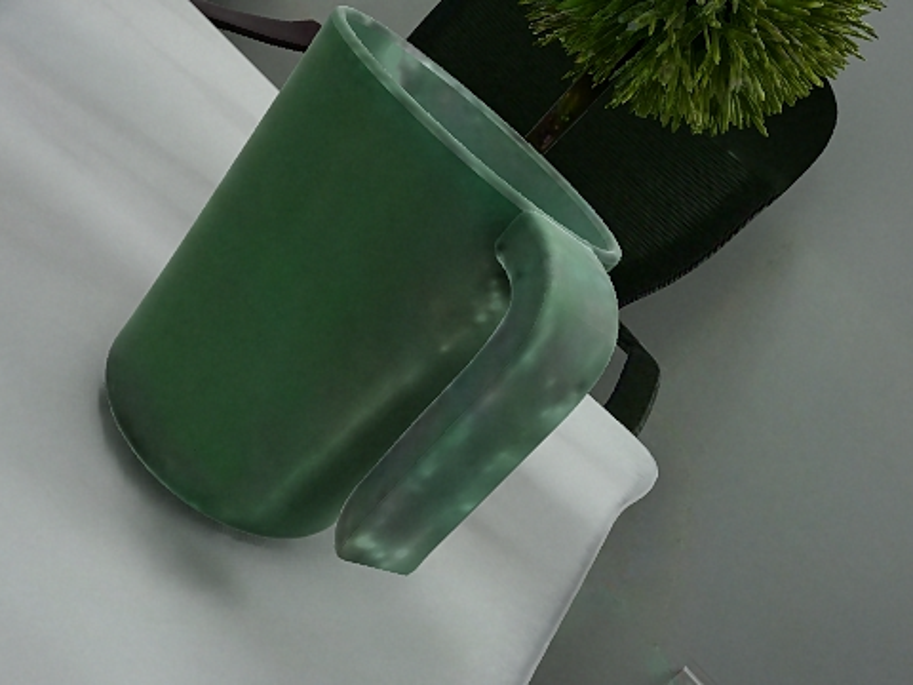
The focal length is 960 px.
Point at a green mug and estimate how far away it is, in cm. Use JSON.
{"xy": [333, 362], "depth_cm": 20.8}
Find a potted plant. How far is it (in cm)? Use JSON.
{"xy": [660, 58], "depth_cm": 31.5}
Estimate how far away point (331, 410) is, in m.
0.214
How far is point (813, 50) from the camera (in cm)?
31.8
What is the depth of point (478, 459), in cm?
19.1
